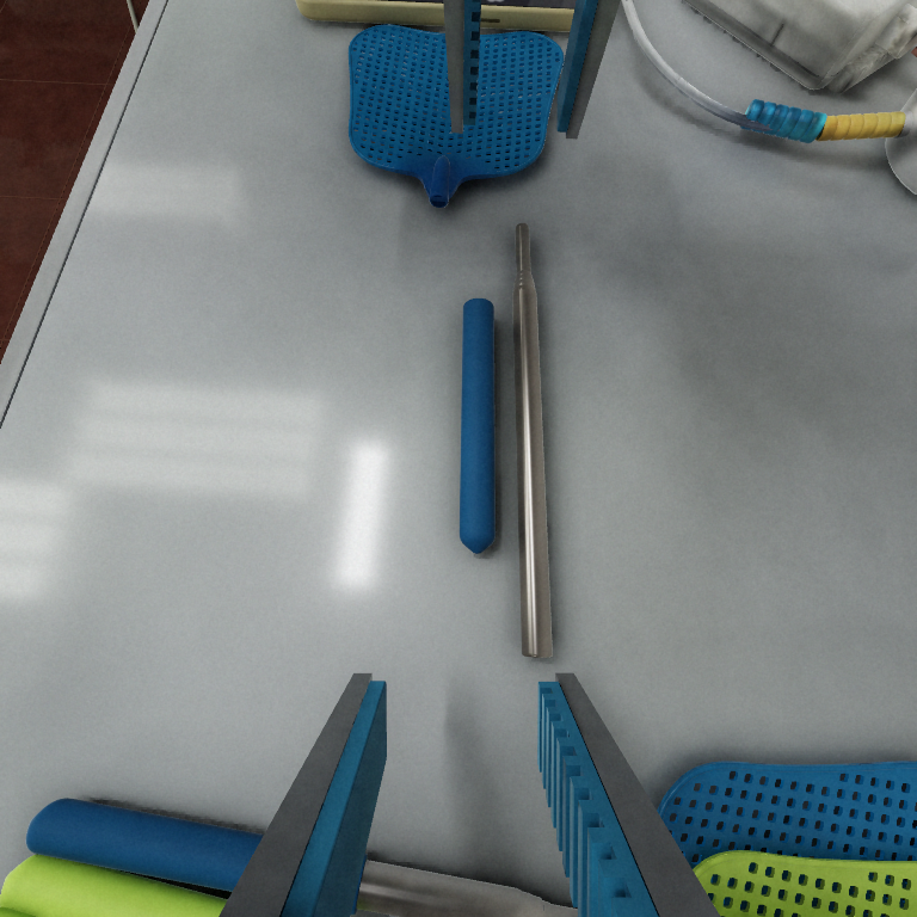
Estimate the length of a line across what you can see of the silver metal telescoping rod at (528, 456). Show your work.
True size ≈ 16.6 cm
Endpoints: (518, 223), (537, 657)
Apparent size = √((537 − 518)² + (657 − 223)²) = 434 px
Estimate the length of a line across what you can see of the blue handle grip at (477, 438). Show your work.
True size ≈ 9.4 cm
Endpoints: (477, 298), (477, 553)
Apparent size = 553 − 298 = 255 px
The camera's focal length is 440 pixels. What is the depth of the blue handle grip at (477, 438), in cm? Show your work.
Distance from the camera = focal length × true size ÷ apparent size = 440 × 9.4 ÷ 255 = 16.2 cm
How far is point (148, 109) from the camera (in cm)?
21.3
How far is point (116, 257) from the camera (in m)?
0.19
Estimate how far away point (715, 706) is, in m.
0.14
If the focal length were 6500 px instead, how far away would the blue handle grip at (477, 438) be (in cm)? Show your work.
Distance from the camera = focal length × true size ÷ apparent size = 6500 × 9.4 ÷ 255 = 239.6 cm
